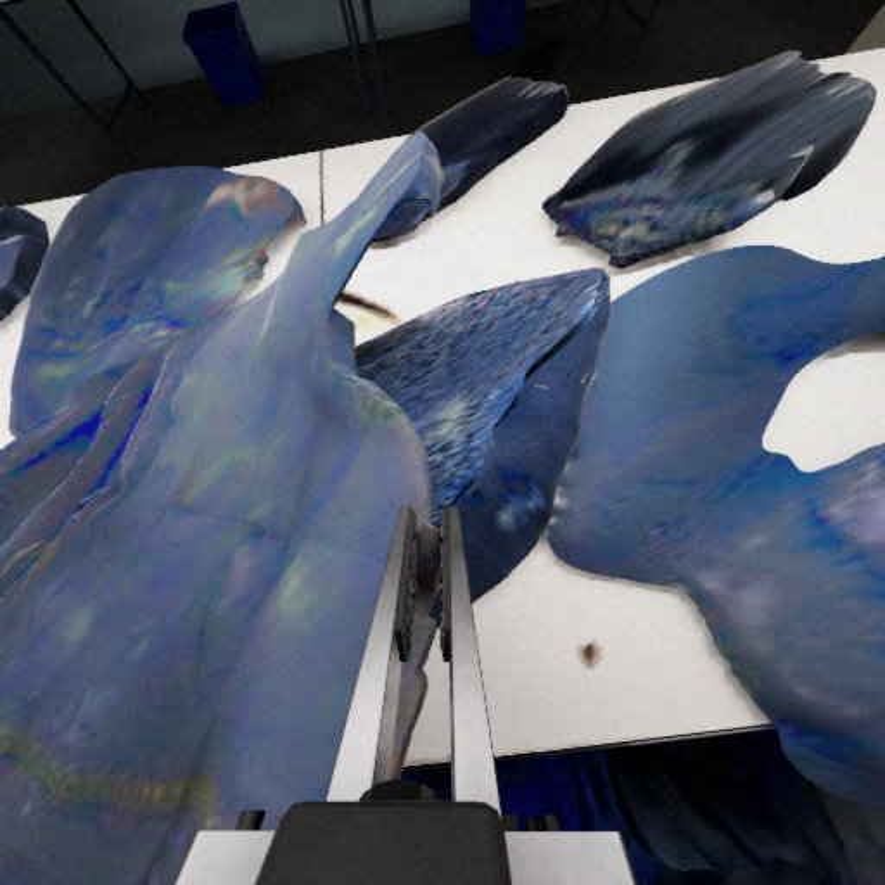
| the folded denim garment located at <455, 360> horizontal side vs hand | right |
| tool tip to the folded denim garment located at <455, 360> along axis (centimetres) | 28.1 |
